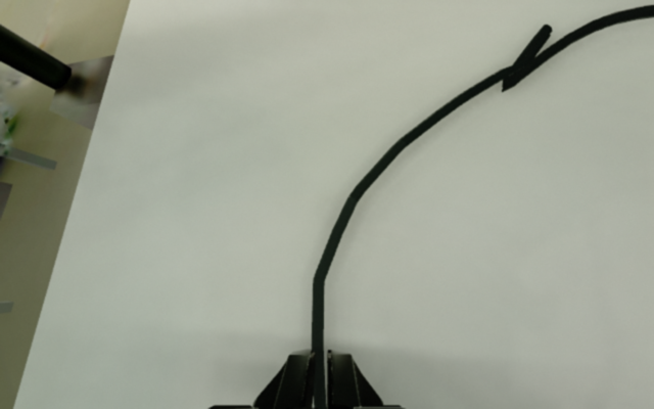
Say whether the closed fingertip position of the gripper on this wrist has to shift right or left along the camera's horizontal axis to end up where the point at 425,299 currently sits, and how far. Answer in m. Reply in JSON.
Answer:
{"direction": "right", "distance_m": 0.053}

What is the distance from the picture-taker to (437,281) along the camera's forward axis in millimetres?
131

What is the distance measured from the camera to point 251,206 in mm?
166

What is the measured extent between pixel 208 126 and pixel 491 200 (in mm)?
191

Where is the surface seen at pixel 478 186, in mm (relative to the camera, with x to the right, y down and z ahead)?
(81, -10, 137)

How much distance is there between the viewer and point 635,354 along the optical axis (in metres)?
0.107

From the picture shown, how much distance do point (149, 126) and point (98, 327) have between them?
14.9 cm

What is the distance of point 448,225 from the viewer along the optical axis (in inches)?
5.36

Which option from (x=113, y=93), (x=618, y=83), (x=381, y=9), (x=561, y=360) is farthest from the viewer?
(x=113, y=93)

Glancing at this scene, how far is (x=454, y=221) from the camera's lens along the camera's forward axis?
0.446 ft

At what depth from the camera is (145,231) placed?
18.1 cm

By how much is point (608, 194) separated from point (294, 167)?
0.533 feet

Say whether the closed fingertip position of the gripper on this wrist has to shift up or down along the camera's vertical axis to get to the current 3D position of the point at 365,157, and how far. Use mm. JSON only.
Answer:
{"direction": "up", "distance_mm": 97}

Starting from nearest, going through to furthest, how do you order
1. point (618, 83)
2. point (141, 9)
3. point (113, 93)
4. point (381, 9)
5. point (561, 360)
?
point (561, 360)
point (618, 83)
point (381, 9)
point (113, 93)
point (141, 9)

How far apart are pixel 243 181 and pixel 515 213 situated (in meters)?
0.159

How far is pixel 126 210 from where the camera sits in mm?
190

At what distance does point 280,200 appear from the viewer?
16.2cm

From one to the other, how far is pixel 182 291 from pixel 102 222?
3.62 inches

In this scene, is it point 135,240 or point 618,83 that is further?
point 135,240

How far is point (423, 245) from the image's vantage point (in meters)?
0.136

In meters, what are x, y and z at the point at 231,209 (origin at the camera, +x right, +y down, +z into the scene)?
(-0.063, 0.003, 0.169)

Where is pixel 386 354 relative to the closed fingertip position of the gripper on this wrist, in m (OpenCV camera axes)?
(0.033, 0.006, 0.010)

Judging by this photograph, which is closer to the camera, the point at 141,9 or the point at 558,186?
the point at 558,186

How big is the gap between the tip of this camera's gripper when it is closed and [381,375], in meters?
0.035

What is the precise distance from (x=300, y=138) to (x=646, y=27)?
0.198 m

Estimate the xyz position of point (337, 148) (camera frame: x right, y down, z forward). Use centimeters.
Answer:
(0.7, -3.5, 16.2)
